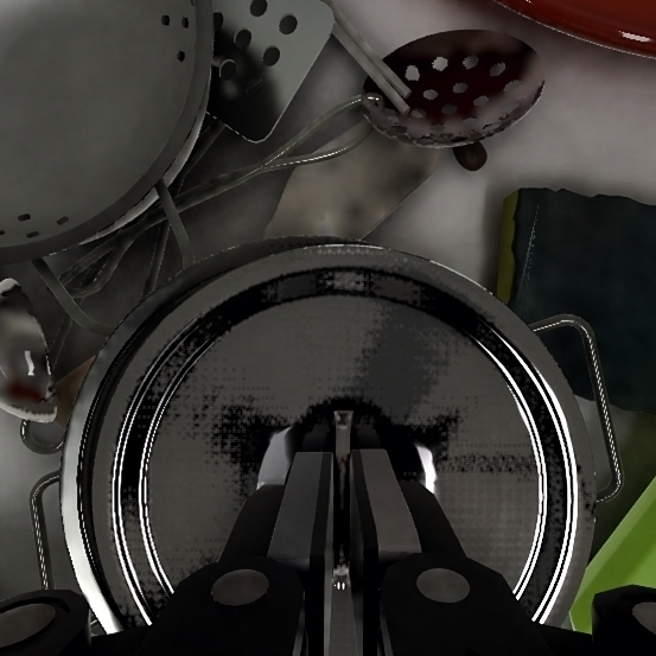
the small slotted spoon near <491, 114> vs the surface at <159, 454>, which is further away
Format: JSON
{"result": "small slotted spoon near <491, 114>"}
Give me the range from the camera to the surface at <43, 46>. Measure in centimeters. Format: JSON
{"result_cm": 12.4}
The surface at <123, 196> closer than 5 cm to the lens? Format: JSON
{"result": false}
